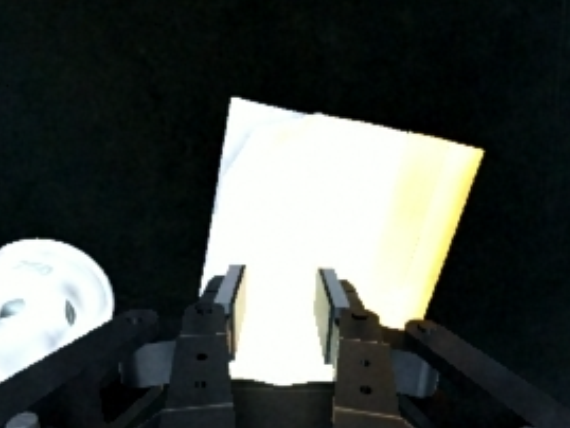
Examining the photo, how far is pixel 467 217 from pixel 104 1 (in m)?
0.237

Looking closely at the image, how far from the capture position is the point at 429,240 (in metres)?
0.240

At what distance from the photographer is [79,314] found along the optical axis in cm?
19.5

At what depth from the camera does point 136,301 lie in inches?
9.22

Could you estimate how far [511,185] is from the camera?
0.808 ft

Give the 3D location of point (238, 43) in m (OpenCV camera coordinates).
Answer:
(-0.024, -0.086, 0.206)

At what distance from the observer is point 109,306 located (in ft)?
0.751

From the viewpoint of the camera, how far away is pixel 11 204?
211mm

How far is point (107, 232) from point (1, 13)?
11.4 centimetres

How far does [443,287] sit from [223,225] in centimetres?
15.8

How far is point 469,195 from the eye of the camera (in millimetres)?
244

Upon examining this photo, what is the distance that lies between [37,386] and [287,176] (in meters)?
0.165

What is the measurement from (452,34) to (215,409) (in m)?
0.228

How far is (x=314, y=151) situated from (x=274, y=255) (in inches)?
2.61

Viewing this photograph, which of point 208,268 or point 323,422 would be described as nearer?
point 323,422

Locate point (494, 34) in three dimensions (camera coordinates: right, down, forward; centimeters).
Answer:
(11.7, -9.7, 22.1)

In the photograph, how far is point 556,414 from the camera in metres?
0.074

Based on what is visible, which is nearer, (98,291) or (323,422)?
(323,422)

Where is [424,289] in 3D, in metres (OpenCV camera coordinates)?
(0.094, 0.053, 0.250)

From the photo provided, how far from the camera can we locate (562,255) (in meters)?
0.265
